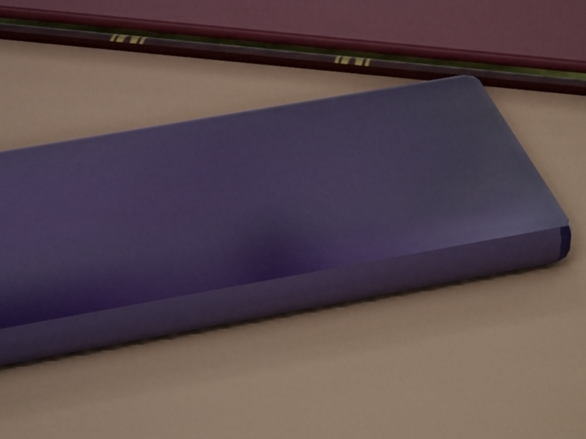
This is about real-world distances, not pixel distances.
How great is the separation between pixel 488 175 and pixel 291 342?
0.061m

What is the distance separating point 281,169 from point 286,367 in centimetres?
5.3

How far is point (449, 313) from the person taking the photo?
0.477 metres

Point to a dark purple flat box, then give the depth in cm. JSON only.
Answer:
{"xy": [108, 274], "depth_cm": 46.7}

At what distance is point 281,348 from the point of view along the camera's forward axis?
468mm

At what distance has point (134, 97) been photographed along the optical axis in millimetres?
541

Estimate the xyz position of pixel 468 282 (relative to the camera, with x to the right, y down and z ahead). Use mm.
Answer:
(38, 14, 485)

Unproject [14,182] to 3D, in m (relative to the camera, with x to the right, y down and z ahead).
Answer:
(-0.061, -0.008, 0.492)

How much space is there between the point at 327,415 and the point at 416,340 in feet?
0.098

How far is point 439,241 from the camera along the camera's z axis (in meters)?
0.477

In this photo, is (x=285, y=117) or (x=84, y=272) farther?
(x=285, y=117)

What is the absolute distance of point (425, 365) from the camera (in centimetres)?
46.4

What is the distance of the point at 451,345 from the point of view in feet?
1.537

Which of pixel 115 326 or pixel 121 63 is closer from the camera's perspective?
pixel 115 326

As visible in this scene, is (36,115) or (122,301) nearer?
(122,301)

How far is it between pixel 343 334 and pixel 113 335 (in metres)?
0.048

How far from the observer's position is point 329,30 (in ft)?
1.806

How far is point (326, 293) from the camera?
0.473 m
